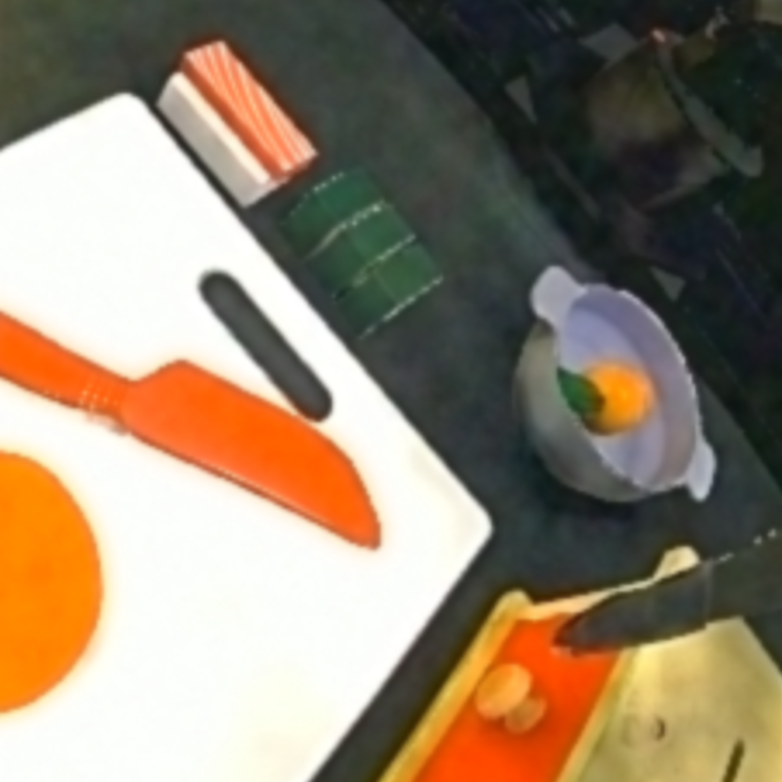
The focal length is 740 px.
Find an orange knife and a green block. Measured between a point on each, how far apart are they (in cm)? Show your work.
Orange knife: pixel (237, 427), depth ≈ 29.0 cm
Green block: pixel (351, 195), depth ≈ 33.0 cm
Gap in the image plane ≈ 11.3 cm
Depth gap = 33.0 − 29.0 = 4.0 cm
Straight-line distance = √(gap in the image plane² + depth gap²) = √(11.3² + 4.0²) = 12.0 cm
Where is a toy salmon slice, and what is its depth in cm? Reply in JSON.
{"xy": [285, 157], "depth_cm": 32.1}
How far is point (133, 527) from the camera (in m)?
0.256
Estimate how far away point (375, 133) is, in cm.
41.0
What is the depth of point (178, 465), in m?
0.274
